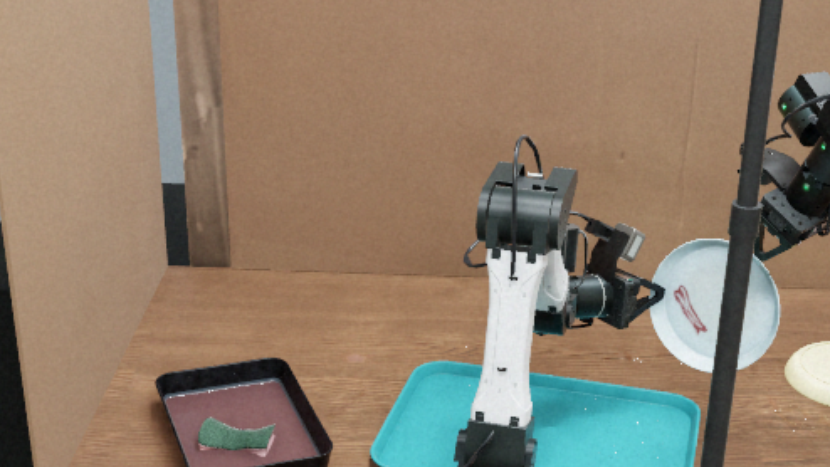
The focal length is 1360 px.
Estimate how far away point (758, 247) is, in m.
1.71
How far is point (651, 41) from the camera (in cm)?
207.0
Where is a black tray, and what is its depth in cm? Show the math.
Position in the image: (299, 446)
Edges: (174, 438), (315, 412)
Apparent size = sqrt((315 - 174)^2 + (438 - 412)^2) = 143 px
Real size: about 18.6 cm
Depth = focal length * real size / apparent size = 1360 * 18.6 / 143 = 176.9 cm
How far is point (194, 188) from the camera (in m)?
2.20
